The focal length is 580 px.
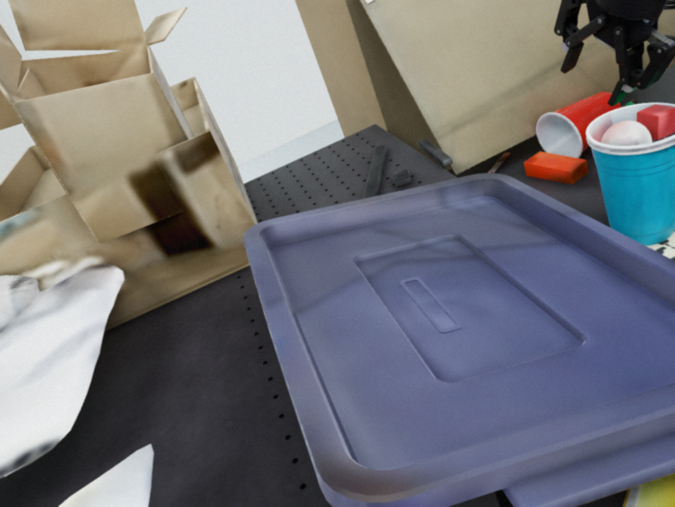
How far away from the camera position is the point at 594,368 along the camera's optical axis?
33.1 centimetres

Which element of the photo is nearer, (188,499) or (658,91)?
(188,499)

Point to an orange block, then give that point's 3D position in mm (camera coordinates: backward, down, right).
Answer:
(539, 162), at (-789, -123, 273)

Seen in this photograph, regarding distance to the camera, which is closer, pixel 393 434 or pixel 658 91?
pixel 393 434

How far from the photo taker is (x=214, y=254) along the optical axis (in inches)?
26.84

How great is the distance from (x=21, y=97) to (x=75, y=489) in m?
0.363

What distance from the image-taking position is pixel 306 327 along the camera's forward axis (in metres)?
0.409

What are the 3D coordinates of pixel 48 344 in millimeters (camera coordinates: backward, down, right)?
(-546, 85, -270)

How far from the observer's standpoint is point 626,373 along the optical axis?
1.060 feet

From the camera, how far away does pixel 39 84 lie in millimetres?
635

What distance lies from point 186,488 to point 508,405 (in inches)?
10.32

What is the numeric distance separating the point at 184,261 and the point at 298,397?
0.400 m

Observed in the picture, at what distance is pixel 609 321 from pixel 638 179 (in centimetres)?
25.2

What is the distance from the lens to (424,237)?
518mm

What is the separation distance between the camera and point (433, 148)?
2.559ft

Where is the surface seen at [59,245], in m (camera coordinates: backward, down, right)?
(-0.631, -0.008, -0.300)

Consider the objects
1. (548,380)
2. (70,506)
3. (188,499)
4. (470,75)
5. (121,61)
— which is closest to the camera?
(548,380)

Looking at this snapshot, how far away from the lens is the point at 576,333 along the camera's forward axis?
0.367 m
